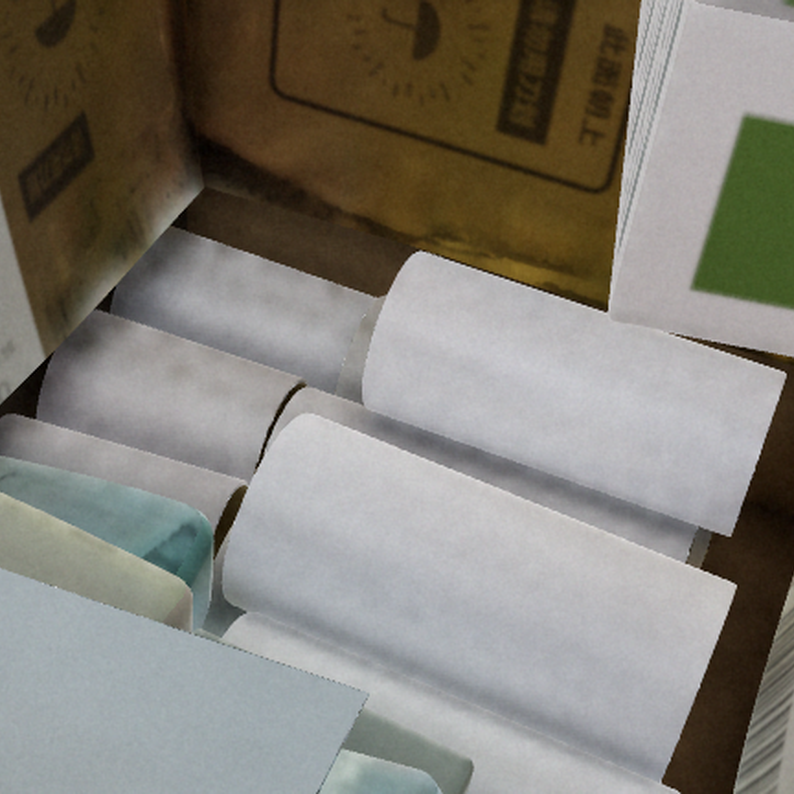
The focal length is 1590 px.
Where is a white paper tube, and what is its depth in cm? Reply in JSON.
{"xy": [515, 366], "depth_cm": 39.2}
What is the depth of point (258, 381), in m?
0.42
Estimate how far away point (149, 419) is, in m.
0.42
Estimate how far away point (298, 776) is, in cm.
23.4
